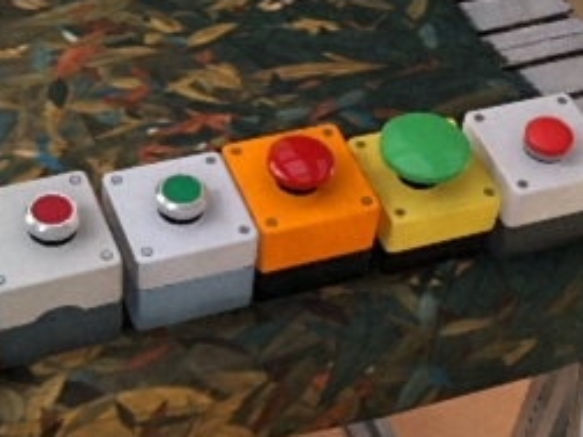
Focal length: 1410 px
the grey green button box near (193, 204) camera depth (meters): 0.789
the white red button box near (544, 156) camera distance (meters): 0.859
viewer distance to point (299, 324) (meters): 0.837
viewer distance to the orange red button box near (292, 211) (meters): 0.811
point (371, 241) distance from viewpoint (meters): 0.841
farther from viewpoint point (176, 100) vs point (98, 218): point (176, 100)
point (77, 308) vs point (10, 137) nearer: point (77, 308)
